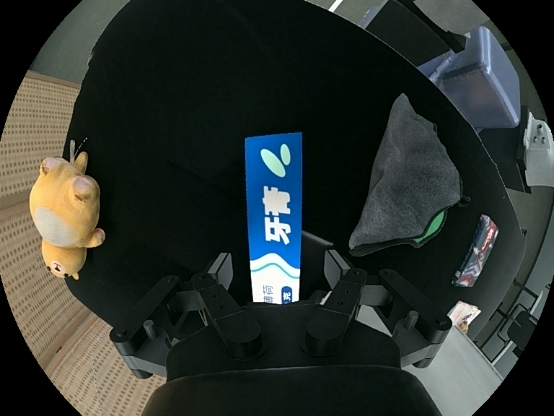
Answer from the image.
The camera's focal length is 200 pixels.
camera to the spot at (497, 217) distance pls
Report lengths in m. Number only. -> 0.246
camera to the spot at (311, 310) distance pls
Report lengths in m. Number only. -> 0.075
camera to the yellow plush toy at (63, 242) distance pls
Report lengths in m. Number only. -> 0.140
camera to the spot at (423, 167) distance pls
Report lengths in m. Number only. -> 0.193
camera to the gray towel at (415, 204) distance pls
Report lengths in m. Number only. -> 0.210
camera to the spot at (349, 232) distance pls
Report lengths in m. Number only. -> 0.235
